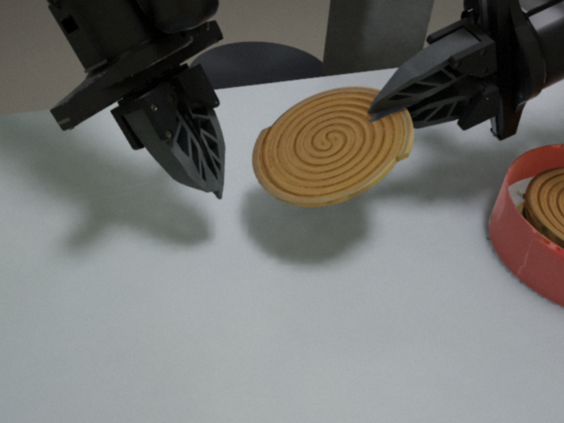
Question: Can you tell if the surface at 314,53 is closer to the camera than the pink round box near 530,250?
Answer: No.

Question: How long would a straight line from the brown mosquito coil near 334,173 to the pink round box near 530,250 be, in centimeters? Round it. Digits only.
Answer: 16

Question: For the surface at 351,6 and the surface at 335,200, which is farther from the camera?
Answer: surface at 351,6

Question: Could you estimate how far the brown mosquito coil near 334,173 is from the camera, in centimeters? Round it. Digits only.
Answer: 42

Question: Between the surface at 143,18 and the surface at 295,65, which is nearer the lens?
Answer: surface at 143,18

